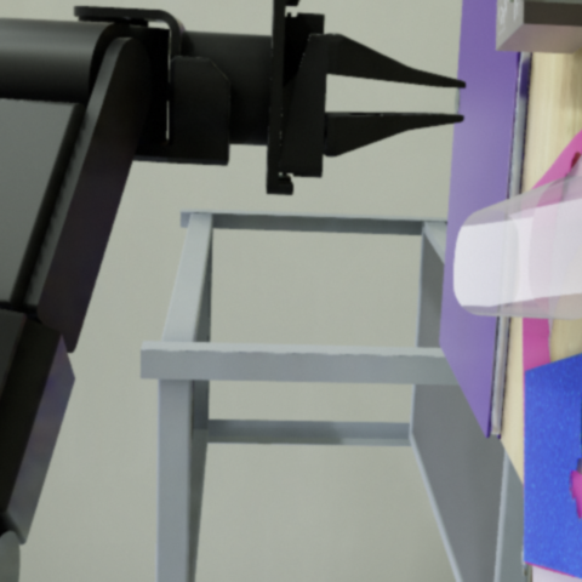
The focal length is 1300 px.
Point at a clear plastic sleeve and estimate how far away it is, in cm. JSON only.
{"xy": [558, 252], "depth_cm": 95.4}
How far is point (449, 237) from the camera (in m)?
1.406
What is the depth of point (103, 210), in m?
0.584
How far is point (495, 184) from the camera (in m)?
1.156
